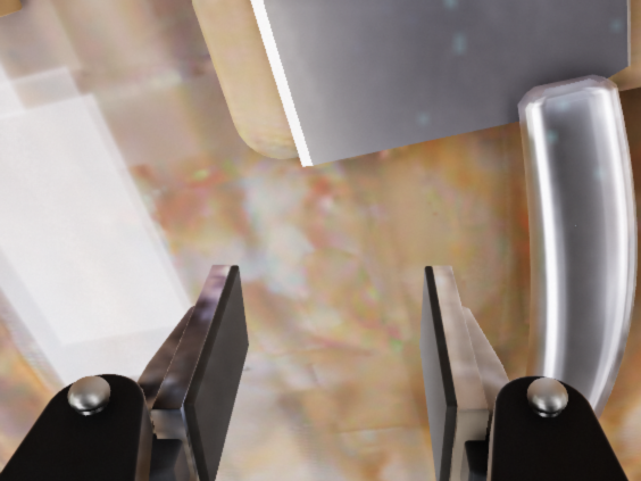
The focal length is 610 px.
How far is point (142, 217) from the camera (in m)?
0.197
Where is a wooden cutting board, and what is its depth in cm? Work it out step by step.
Pixel: (269, 137)
Edges: (221, 86), (271, 69)
Size in pixels = sqrt((271 - 221)**2 + (86 - 69)**2) = 53 px
Physical size ~ 1.4 cm
Distance from the camera = focal length * physical size / size in pixels = 610 * 1.4 / 53 = 16.1 cm
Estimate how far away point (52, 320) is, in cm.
22.2
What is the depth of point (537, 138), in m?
0.148
